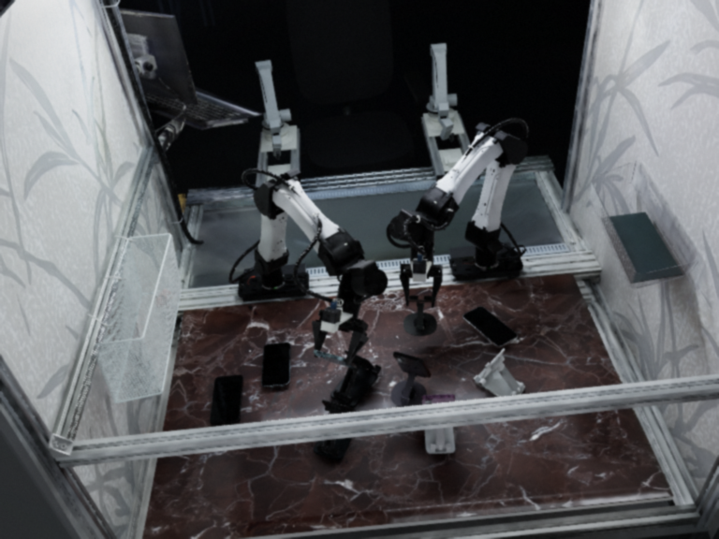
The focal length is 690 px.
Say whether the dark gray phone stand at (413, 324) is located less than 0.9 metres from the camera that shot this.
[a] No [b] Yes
a

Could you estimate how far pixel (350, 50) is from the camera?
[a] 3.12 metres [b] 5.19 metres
a

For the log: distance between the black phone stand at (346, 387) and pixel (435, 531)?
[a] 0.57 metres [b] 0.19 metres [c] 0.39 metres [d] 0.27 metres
c

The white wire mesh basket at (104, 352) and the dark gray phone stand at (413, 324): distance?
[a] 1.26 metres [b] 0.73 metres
b

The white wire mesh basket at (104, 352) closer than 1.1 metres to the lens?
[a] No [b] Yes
a

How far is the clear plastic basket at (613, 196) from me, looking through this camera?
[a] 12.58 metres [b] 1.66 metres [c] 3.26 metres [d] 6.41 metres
b

